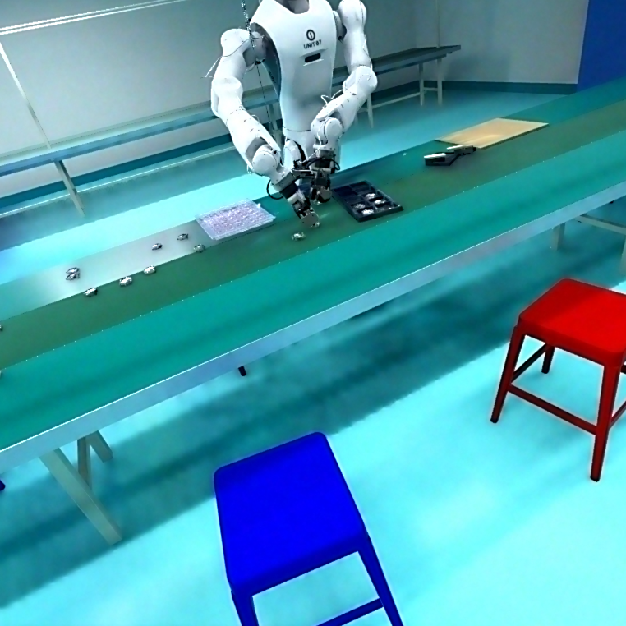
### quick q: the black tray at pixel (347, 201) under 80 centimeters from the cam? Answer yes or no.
no

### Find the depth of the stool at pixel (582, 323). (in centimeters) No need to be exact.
approx. 123 centimeters

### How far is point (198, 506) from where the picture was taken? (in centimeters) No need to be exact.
approx. 148 centimeters

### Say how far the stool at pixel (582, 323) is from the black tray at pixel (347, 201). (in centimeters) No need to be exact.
approx. 86 centimeters

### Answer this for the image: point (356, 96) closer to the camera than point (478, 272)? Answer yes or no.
yes

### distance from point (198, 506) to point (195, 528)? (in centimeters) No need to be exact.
approx. 8 centimeters

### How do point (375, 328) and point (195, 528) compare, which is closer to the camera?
point (195, 528)

